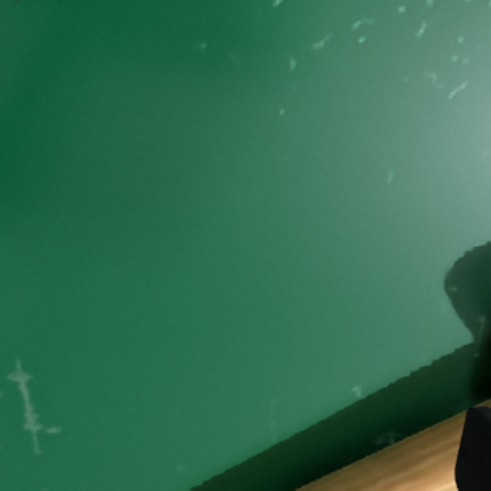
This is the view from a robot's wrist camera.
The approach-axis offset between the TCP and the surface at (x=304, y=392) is 12.6 cm.
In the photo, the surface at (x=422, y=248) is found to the right of the gripper.
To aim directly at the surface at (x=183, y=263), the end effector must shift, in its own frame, down.
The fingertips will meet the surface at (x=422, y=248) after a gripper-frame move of 8.4 cm to the right, 3.5 cm down and 12.6 cm forward.
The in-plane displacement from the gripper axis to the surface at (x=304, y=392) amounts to 5.0 cm to the right and 9.1 cm down.
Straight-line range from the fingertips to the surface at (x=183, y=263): 13.2 cm.
